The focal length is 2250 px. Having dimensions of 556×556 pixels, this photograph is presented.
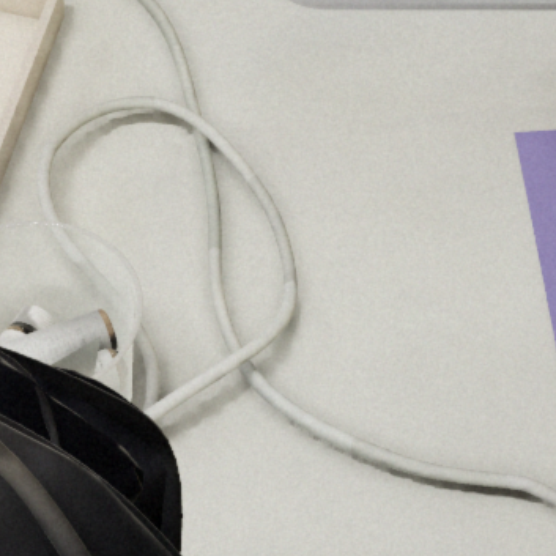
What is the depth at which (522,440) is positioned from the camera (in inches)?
45.58

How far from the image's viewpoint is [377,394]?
1179 mm

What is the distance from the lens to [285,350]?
120.0 centimetres

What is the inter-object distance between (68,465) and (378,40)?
75.2cm

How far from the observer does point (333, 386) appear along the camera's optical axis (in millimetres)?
1183

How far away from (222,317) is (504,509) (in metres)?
0.19

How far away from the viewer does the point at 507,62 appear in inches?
52.62

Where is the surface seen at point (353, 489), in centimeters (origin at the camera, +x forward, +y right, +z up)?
(114.1, 3.8, -10.7)

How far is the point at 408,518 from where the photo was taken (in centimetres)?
112.8

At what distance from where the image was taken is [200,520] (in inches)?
44.54

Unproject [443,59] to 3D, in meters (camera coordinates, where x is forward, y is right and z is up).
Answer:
(1.340, 0.099, 0.131)

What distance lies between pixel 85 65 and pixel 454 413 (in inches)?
13.15

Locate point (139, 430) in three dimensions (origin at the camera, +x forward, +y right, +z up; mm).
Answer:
(739, -45, -50)

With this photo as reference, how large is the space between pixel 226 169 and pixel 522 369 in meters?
0.22

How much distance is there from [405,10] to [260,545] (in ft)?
1.30

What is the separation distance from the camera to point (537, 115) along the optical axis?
1307 millimetres

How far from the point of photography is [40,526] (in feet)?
2.06

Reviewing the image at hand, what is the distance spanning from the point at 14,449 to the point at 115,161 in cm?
67.4
